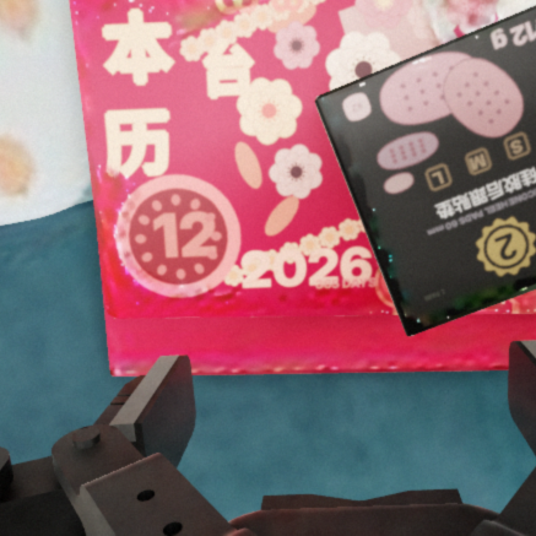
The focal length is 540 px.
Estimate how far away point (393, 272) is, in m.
0.179
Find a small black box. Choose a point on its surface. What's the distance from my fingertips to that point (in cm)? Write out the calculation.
Where the fingertips would meet: at (349, 371), depth ≈ 15.2 cm
Small black box: at (464, 153), depth ≈ 17.1 cm
Forward = object depth - fingertip depth = 17.1 - 15.2 = 1.9 cm
Right of the fingertips ≈ 3.7 cm
Down from the fingertips ≈ -6.4 cm
Distance = √(forward² + right² + down²) = √(1.9² + 3.7² + (-6.4)²) = 7.6 cm
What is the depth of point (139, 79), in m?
0.216
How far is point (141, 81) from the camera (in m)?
0.216
